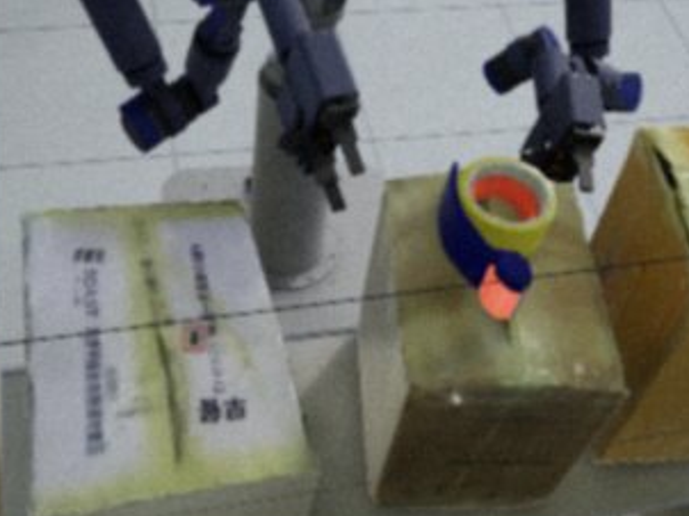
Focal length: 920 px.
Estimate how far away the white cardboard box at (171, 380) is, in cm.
94.4
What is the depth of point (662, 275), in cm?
89.8
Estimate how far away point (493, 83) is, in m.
1.283
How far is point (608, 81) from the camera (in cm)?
140.1
